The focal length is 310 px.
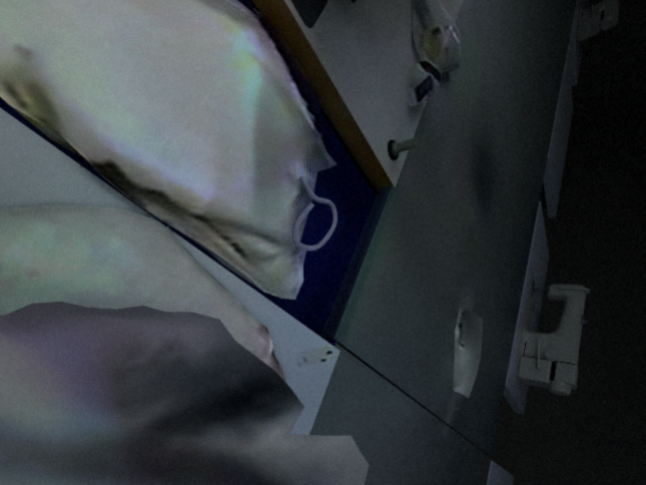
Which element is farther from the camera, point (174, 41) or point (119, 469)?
point (174, 41)

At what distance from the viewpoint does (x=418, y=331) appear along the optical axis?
0.707 metres

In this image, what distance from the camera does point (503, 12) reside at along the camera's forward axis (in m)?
1.246

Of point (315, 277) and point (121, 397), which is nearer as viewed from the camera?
point (121, 397)

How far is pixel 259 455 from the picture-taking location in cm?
8.7

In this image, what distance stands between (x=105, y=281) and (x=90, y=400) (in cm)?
19.9

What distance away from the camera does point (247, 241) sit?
36.6cm

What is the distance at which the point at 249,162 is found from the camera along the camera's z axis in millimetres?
371

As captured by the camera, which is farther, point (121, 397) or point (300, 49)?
point (300, 49)

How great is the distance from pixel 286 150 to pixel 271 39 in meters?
0.153

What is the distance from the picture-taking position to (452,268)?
87.2 centimetres

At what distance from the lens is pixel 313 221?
1.952ft

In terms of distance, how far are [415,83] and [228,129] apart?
45.8cm

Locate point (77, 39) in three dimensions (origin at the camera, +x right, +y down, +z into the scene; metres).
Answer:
(-0.195, -0.153, 0.267)

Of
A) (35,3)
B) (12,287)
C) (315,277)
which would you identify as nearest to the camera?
(12,287)

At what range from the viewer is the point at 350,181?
655 mm

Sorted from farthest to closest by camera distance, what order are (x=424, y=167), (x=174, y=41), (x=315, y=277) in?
(x=424, y=167)
(x=315, y=277)
(x=174, y=41)

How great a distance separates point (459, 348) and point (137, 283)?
857 millimetres

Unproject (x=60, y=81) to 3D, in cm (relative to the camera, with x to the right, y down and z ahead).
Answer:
(-20.1, -11.7, 25.0)

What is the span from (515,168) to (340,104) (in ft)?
3.783

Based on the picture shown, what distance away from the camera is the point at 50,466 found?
86mm

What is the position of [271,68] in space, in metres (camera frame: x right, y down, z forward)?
(-0.069, -0.212, 0.446)

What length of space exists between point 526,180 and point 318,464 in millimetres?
1788
